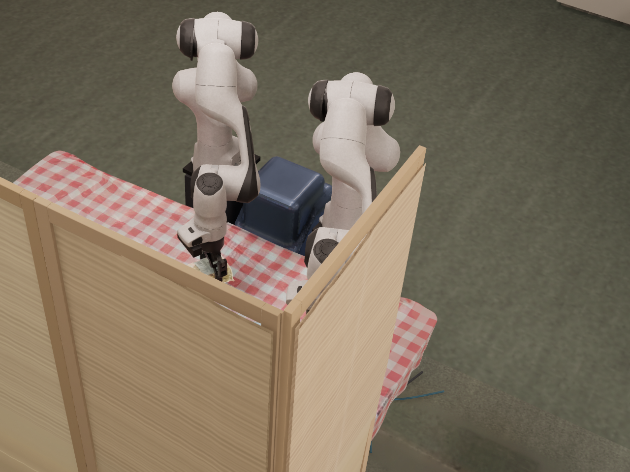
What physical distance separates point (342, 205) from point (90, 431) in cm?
110.8

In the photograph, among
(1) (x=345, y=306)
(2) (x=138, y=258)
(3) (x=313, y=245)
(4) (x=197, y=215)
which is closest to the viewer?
(2) (x=138, y=258)

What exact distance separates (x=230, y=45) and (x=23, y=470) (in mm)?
1219

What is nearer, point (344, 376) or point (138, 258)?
point (138, 258)

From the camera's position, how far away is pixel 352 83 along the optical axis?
2.448 m

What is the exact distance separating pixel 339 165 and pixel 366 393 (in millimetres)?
553

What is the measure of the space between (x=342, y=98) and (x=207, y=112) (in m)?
0.398

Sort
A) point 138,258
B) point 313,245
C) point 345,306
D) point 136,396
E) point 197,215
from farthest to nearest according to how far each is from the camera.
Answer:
point 197,215
point 313,245
point 136,396
point 345,306
point 138,258

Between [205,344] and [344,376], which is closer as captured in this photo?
[205,344]

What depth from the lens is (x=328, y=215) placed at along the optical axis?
116.43 inches

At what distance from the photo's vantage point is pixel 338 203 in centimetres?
288.2

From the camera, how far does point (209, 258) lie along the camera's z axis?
2664 mm

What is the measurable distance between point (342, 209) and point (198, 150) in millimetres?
536

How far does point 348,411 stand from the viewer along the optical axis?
2037 mm

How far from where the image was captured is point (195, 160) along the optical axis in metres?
3.144

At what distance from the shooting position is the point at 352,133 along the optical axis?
7.639 ft

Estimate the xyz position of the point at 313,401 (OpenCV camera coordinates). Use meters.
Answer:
(-0.002, 0.297, 1.736)

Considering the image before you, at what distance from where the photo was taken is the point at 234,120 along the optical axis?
2.563 metres

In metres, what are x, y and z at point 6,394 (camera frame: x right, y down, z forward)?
(-0.693, 0.356, 2.180)

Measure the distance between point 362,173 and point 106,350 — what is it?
0.814 m

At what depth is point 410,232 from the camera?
1.910 metres

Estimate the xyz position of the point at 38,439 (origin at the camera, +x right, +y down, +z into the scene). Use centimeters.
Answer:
(-64.1, 47.1, 224.5)

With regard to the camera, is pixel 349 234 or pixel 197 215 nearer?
pixel 349 234
